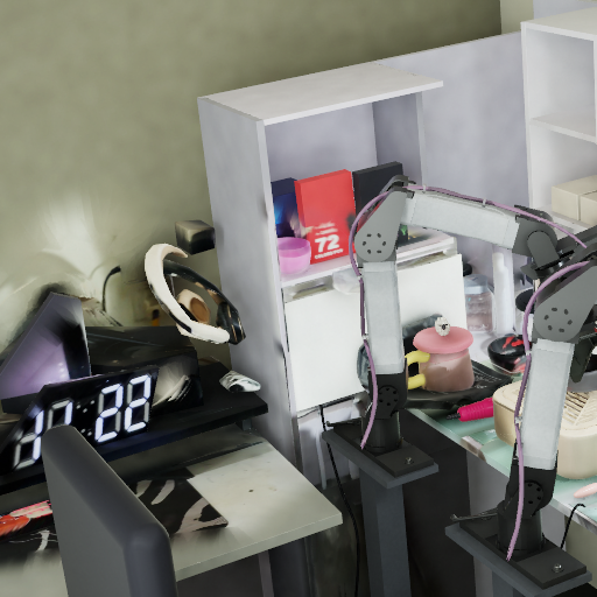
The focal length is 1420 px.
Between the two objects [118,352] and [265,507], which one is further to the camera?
[118,352]

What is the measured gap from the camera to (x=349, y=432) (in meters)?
2.419

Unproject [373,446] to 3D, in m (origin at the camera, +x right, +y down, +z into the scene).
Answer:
(0.124, 0.244, 2.343)

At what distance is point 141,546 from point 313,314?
941mm

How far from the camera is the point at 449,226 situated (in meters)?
2.195

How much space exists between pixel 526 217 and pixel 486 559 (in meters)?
0.527

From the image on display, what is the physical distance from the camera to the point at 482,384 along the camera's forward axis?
2561 mm

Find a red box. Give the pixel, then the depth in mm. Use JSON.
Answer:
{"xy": [321, 218], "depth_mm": 2547}

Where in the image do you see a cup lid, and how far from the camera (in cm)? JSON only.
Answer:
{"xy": [449, 338], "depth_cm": 256.2}

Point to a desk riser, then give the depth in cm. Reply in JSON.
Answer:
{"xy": [229, 405], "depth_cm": 257.0}

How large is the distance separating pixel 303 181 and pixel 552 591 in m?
0.914

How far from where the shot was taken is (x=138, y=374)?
2460 millimetres

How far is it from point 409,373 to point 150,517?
101.8cm

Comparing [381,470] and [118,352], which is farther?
[118,352]

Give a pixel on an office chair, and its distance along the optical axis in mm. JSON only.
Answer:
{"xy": [97, 543], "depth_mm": 1793}

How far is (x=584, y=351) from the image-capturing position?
2.255 meters

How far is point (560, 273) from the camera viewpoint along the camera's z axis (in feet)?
6.082

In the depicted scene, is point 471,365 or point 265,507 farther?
point 471,365

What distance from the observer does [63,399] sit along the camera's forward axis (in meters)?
2.409

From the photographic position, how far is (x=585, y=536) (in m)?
3.252

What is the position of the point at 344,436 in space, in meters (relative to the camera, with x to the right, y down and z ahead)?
(0.078, 0.235, 2.413)
